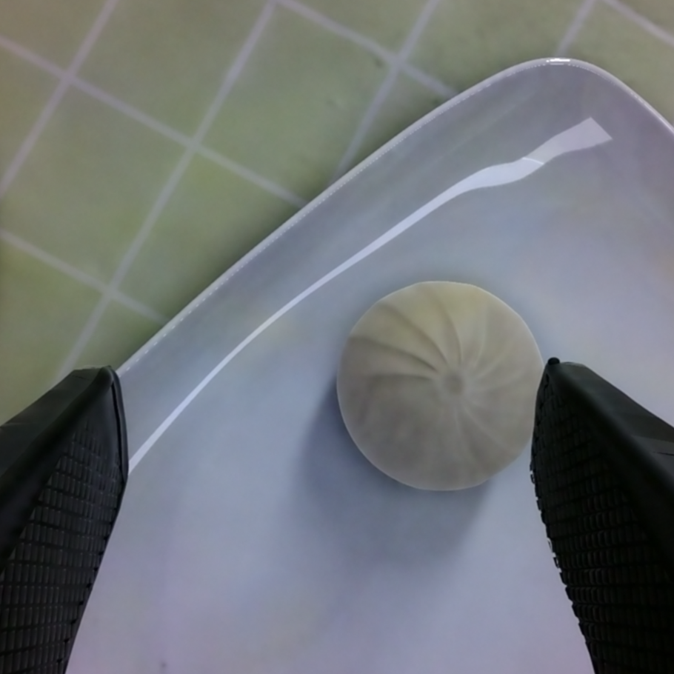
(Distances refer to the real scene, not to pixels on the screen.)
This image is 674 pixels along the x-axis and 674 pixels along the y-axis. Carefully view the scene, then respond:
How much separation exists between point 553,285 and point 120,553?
0.452 feet

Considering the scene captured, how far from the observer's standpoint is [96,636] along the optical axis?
0.193m

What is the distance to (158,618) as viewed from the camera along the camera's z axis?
0.196m

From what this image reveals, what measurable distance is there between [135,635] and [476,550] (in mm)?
93

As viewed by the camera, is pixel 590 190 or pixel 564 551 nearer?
pixel 564 551

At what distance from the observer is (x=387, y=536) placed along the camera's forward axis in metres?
0.199

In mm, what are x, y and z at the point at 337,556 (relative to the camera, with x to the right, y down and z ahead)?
(0, 59, 199)

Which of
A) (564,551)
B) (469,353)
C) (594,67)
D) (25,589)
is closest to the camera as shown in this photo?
(25,589)

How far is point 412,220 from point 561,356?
5.6 cm

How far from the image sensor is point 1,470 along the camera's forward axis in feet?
0.270

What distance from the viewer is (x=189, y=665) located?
19.6 cm

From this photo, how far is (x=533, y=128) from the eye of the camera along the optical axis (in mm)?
194

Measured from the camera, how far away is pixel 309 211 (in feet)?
0.612

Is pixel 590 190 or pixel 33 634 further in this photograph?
pixel 590 190

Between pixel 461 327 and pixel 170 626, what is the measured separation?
111mm

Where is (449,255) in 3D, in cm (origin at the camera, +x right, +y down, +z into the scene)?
(3.1, -2.2, 20.3)

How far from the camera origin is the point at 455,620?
199mm

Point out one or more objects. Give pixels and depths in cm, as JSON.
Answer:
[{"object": "steamed bun", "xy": [459, 419], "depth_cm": 16.3}]
